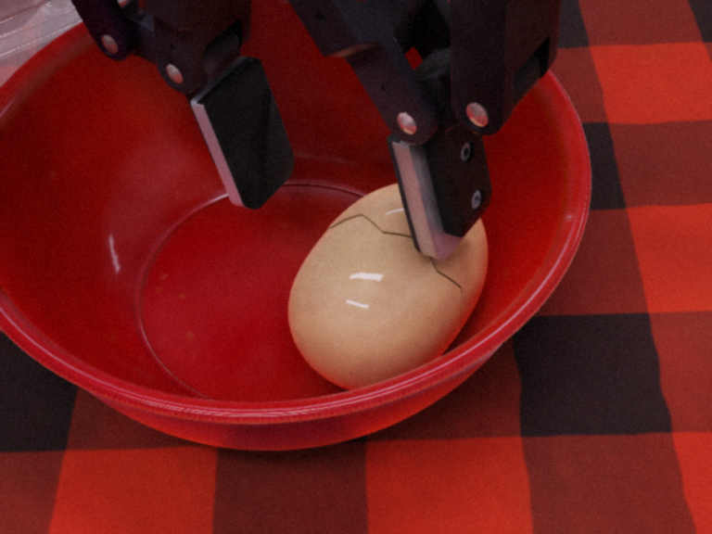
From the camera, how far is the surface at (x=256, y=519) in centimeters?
27.7 centimetres
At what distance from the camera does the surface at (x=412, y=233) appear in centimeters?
26.3 centimetres
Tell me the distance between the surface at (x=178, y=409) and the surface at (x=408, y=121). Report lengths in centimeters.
7.8 centimetres
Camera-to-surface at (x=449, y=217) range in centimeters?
25.8 centimetres
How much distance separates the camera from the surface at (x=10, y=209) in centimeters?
29.7 centimetres
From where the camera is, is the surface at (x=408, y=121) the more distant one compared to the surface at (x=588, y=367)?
no
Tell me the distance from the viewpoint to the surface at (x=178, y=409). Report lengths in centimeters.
23.3 centimetres
